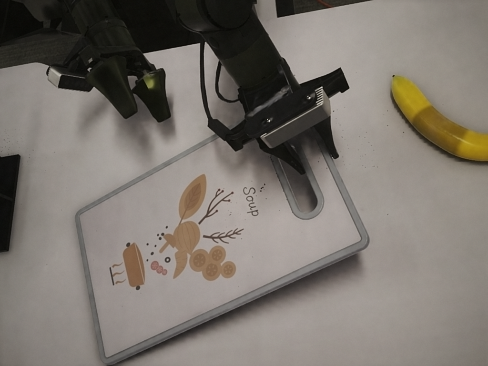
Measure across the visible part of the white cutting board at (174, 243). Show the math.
Actual size ≈ 36.4 cm
Edge pixels: (86, 284), (337, 169)
Size in the image = sqrt((337 - 86)^2 + (284 - 169)^2) = 276 px
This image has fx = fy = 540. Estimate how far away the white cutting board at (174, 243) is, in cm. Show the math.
Depth = focal length * actual size / size in the image = 540 * 36.4 / 276 = 71.2 cm
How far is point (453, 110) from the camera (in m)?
0.736
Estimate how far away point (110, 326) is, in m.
0.686
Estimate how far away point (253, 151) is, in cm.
68.0
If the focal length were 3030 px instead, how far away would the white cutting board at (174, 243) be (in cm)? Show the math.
Depth = focal length * actual size / size in the image = 3030 * 36.4 / 276 = 399.6 cm
